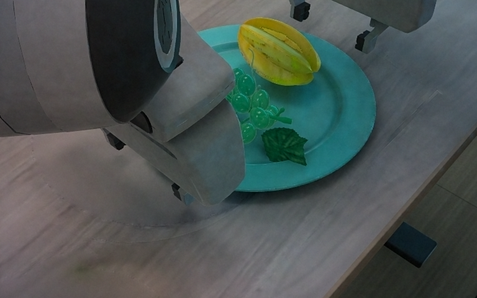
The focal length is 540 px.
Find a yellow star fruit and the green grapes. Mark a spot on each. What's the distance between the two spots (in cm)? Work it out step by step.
Yellow star fruit: at (274, 49), depth ≈ 52.1 cm
Green grapes: at (258, 108), depth ≈ 47.2 cm
Gap in the image plane ≈ 6.2 cm
Depth gap = 52.1 − 47.2 = 4.9 cm
Total distance = √(gap in the image plane² + depth gap²) = √(6.2² + 4.9²) = 7.9 cm
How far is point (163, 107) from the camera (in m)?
0.316
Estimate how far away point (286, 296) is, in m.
0.412
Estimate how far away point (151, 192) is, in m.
0.481
